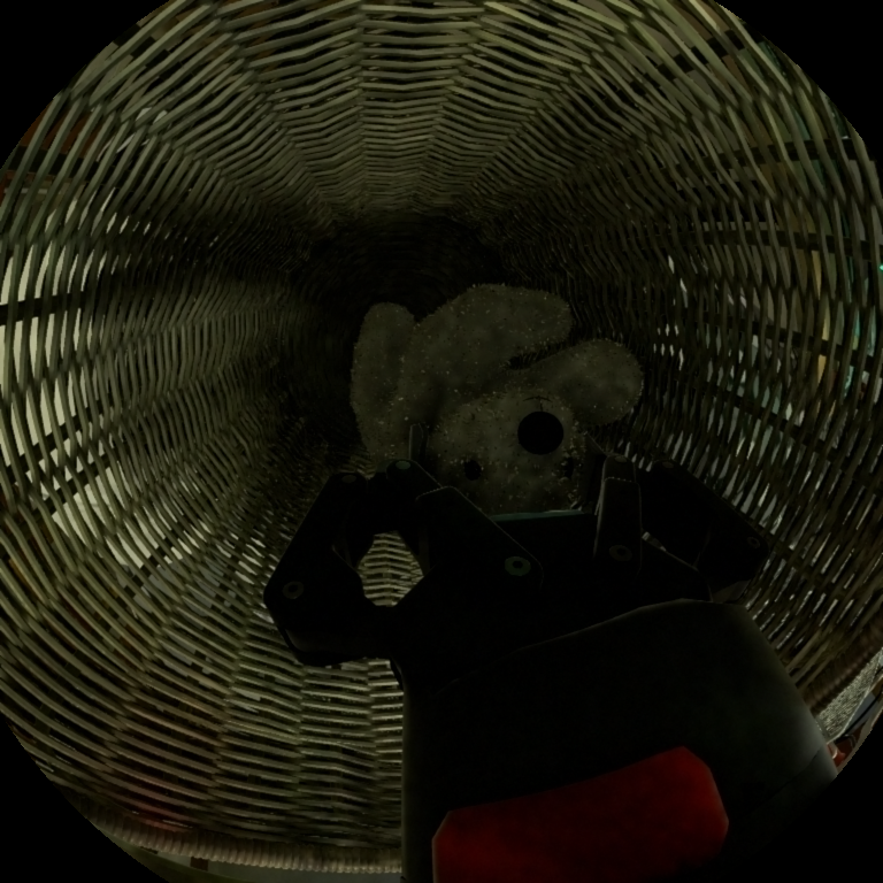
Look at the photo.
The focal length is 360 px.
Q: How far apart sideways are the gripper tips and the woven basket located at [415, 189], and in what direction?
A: Roughly 4 cm to the left.
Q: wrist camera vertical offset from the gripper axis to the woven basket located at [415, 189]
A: 13 cm up.
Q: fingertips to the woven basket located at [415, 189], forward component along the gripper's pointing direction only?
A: Approximately 6 cm.
